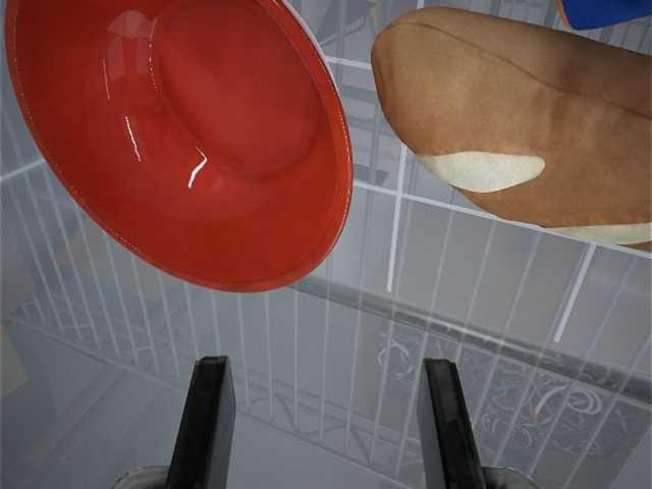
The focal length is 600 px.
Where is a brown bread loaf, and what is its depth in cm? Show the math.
Pixel: (468, 82)
Edge pixels: (497, 216), (538, 25)
Size in pixels = √((538 − 497)² + (216 − 25)²) = 195 px
True size ≈ 6.2 cm
Distance = focal length × true size ÷ size in pixels = 600 × 6.2 ÷ 195 = 19.1 cm
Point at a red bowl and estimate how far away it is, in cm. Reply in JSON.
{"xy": [211, 106], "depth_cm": 28.8}
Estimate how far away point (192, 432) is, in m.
0.117
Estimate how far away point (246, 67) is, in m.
0.267
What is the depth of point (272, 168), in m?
0.294
